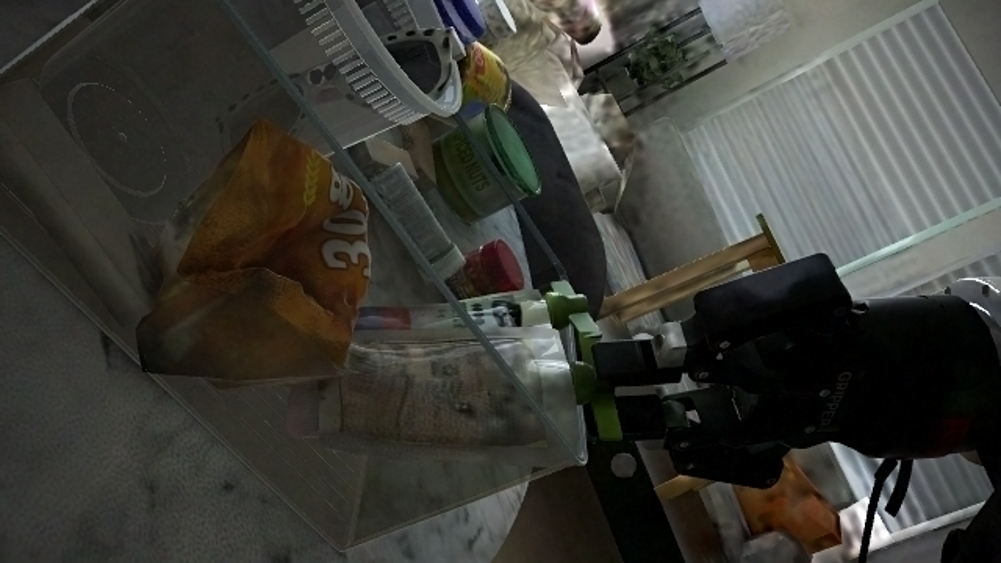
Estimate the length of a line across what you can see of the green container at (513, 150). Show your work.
True span ≈ 8.7 cm
Edges: (490, 104), (535, 195)
Apparent span = √((535 - 490)² + (195 - 104)²) = 102 px
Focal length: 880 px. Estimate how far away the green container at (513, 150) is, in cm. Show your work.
Depth = focal length · true span / apparent span = 880 · 8.7 / 102 = 75.1 cm
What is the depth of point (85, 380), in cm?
32.0
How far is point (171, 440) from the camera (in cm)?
34.5
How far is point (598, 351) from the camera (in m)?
0.39
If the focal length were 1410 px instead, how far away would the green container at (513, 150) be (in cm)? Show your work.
Depth = focal length · true span / apparent span = 1410 · 8.7 / 102 = 120.3 cm
